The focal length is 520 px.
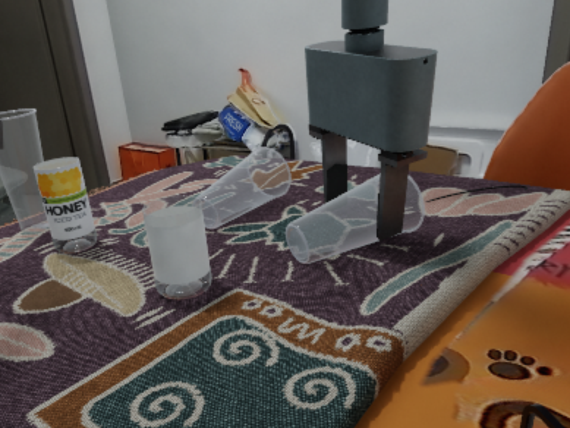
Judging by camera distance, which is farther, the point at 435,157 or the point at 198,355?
the point at 435,157

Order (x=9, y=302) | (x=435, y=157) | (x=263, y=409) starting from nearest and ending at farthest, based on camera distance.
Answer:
(x=263, y=409) < (x=9, y=302) < (x=435, y=157)

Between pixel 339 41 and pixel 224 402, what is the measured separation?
40.2 centimetres

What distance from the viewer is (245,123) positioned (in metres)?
2.320

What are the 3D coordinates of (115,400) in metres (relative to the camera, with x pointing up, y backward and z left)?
(-0.143, -0.369, 0.132)

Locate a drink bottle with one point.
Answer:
(76,232)

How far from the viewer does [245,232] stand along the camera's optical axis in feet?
2.208

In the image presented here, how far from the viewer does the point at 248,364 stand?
0.407 meters

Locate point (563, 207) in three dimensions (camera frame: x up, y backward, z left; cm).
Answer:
(0.3, -68.2, -32.2)

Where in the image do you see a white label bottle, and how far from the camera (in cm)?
[178,277], 50.3 cm

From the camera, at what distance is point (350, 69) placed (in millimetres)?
521

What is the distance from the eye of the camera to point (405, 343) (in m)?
0.424

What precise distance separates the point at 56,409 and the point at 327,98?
1.306 feet

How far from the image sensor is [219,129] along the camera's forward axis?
2.462m

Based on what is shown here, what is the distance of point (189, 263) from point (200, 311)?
4.9 centimetres

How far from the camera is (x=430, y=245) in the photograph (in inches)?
23.61

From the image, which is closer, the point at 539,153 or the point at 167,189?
the point at 167,189

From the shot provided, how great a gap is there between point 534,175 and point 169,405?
76.6cm

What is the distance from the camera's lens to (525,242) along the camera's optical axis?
616 mm

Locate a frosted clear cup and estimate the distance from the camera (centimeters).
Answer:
(326, 232), 55.9 centimeters
